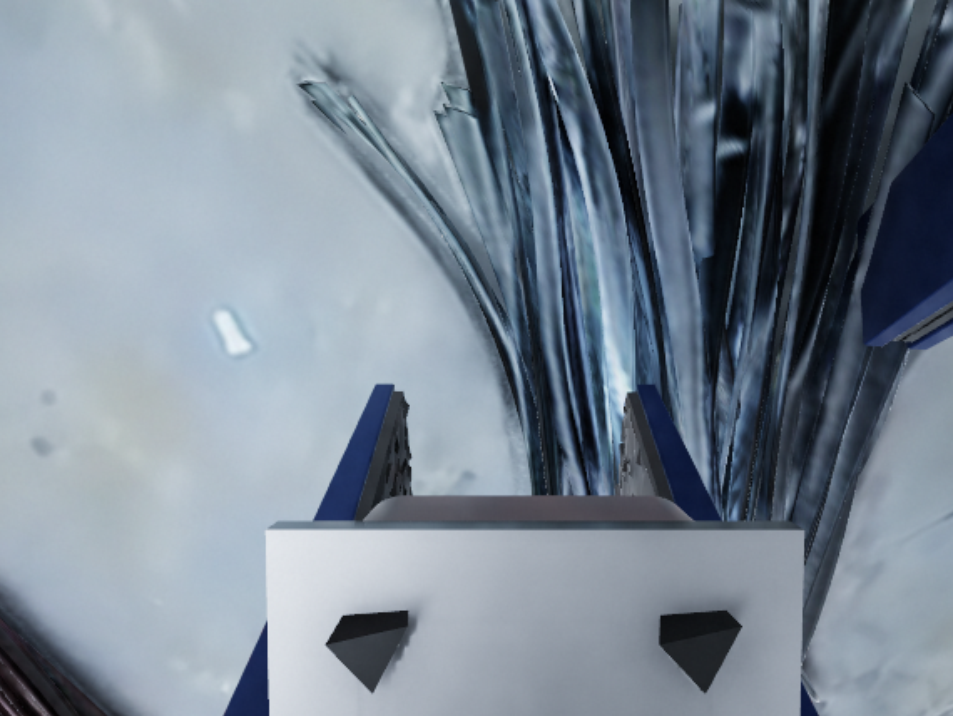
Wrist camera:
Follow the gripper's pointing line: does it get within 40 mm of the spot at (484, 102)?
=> No
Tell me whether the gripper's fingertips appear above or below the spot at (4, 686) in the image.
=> Above
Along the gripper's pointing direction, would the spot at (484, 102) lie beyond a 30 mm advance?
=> No
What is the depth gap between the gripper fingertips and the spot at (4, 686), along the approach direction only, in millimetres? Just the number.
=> 15
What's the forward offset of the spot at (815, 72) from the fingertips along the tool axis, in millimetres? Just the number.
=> 10
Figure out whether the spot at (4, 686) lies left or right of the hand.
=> left
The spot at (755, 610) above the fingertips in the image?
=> No
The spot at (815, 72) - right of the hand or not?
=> Yes
